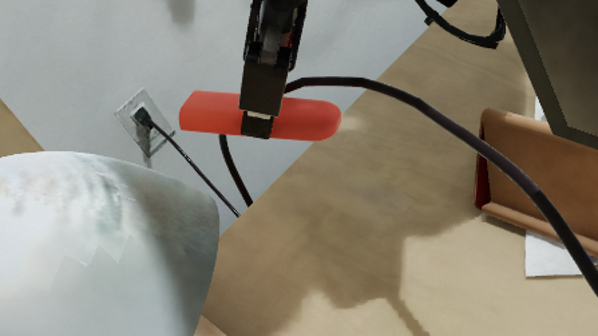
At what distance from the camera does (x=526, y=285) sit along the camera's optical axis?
563 mm

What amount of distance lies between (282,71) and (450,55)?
0.28 meters

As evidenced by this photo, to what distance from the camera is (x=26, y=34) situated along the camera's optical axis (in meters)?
1.35

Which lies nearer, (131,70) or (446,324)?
(446,324)

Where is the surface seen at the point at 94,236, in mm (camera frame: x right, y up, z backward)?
(-62, -21, -262)

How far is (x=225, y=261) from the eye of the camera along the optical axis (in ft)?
2.29

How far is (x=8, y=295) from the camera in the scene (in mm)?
250

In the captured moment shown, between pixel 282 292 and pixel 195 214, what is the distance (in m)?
0.36

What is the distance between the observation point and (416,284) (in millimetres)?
600

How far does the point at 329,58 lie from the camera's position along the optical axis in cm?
175.2

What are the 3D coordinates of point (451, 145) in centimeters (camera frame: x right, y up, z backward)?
(11.7, 1.8, -68.0)

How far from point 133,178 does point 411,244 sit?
1.202 ft

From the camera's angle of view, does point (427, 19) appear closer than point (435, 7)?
Yes

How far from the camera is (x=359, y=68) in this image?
1811mm

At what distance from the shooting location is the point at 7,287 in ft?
0.82

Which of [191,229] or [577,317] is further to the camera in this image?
[577,317]
